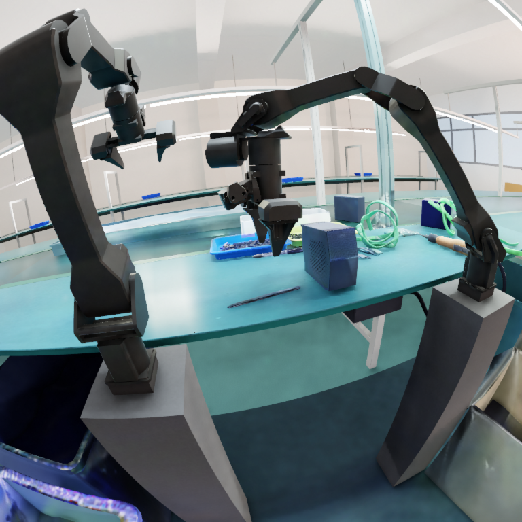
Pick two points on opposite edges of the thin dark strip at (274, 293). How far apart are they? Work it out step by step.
Actual span: about 15.2 cm
Edge pixels: (227, 307), (300, 286)
Apparent span = sqrt((300 - 227)^2 + (307 - 286)^2) = 76 px
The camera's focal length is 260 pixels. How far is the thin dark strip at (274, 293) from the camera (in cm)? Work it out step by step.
Depth = focal length * actual span / apparent span = 260 * 15.2 / 76 = 52.0 cm
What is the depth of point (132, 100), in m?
0.36
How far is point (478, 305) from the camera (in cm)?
36.2
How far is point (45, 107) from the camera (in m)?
0.13
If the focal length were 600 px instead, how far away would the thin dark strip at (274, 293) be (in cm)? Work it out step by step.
Depth = focal length * actual span / apparent span = 600 * 15.2 / 76 = 120.0 cm
